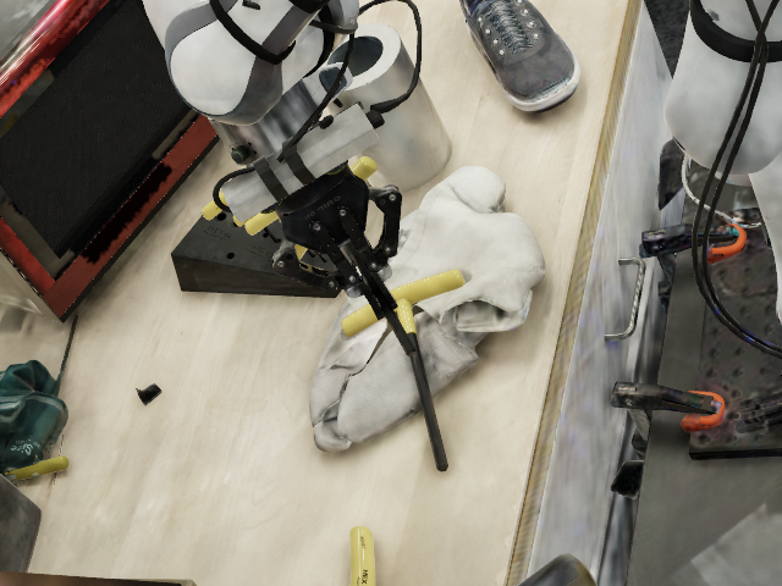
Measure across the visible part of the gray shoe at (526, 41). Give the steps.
Physical size ≈ 8.4 cm
Edges: (488, 65), (553, 26)
Apparent size = √((553 − 488)² + (65 − 26)²) = 76 px
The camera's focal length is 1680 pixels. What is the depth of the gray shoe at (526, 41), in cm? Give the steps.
Distance from the camera = focal length × physical size / apparent size = 1680 × 8.4 / 76 = 185.7 cm
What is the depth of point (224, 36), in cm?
123.3
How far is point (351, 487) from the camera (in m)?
1.554
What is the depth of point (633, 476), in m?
1.581
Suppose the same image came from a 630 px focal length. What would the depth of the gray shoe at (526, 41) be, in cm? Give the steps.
Distance from the camera = focal length × physical size / apparent size = 630 × 8.4 / 76 = 69.6 cm
